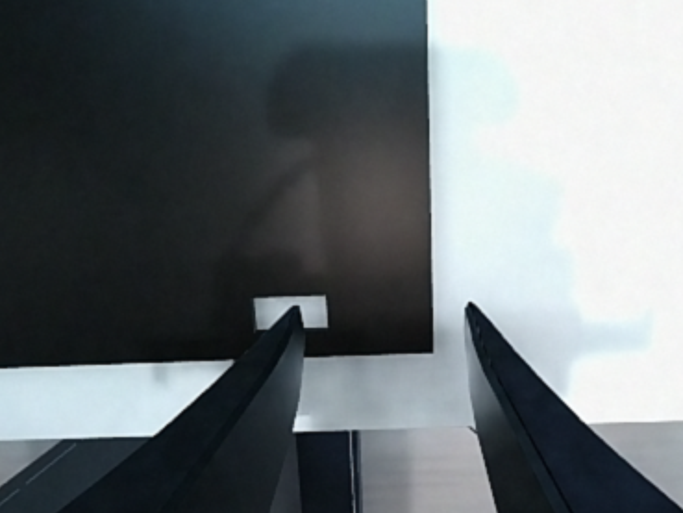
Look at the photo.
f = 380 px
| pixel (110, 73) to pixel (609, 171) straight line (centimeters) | 16 |
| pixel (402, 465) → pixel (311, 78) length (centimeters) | 111 |
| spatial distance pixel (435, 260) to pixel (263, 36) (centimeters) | 9 |
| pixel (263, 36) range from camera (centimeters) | 12 |
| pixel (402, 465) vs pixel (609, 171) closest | pixel (609, 171) |
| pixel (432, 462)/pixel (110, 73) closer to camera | pixel (110, 73) |
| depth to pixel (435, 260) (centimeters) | 13 |
